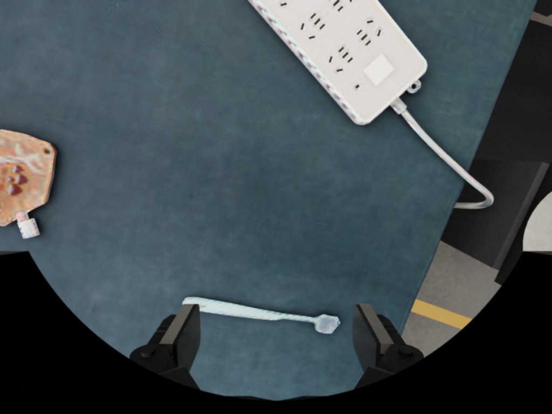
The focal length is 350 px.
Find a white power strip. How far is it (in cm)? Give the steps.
Location: (363, 88)
Edge pixels: (308, 70), (382, 6)
Size in pixels = sqrt((382 - 308)**2 + (70 - 6)**2) = 98 px
True size ~ 9.7 cm
Distance from the camera = focal length * true size / size in pixels = 350 * 9.7 / 98 = 34.6 cm
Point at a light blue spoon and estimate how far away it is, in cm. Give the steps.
Location: (211, 305)
Edge pixels: (184, 298), (337, 326)
Size in pixels = sqrt((337 - 184)**2 + (326 - 298)**2) = 156 px
True size ~ 19.3 cm
Distance from the camera = focal length * true size / size in pixels = 350 * 19.3 / 156 = 43.3 cm
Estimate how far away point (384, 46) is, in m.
0.362
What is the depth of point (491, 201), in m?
0.415
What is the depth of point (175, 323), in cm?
14.3
